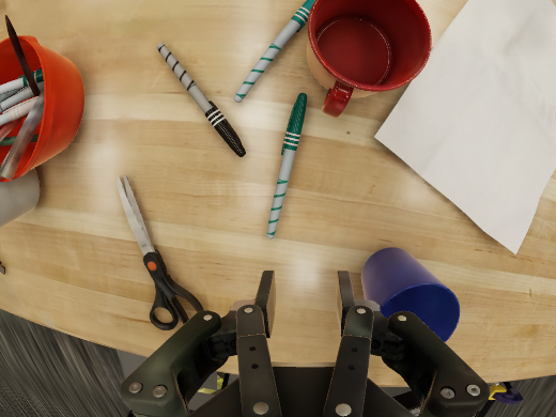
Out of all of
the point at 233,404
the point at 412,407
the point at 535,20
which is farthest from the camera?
the point at 412,407

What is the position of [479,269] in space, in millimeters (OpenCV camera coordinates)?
(236, 67, 302)

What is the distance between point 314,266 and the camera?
31.3 centimetres

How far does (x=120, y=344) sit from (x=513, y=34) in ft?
2.028

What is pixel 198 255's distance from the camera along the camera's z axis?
31.7cm

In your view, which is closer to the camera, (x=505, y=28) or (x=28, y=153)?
(x=505, y=28)

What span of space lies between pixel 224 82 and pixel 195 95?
29 mm

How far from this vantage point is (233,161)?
28.8cm

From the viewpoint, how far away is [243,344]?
107mm

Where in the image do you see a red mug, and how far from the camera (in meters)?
[374, 55], 0.248 meters

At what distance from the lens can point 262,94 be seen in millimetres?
269

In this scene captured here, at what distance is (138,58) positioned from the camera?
264mm

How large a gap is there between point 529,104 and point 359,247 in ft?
0.833

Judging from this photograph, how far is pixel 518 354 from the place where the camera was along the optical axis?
33.7cm

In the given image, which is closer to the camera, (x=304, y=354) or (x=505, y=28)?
(x=505, y=28)

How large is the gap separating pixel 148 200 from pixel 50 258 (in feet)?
0.610

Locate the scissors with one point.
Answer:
[167,286]

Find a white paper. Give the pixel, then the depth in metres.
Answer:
(537,75), 0.232 metres

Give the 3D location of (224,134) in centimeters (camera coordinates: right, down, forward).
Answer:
(-4.9, -6.7, 27.0)

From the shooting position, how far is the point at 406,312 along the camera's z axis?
0.124 meters
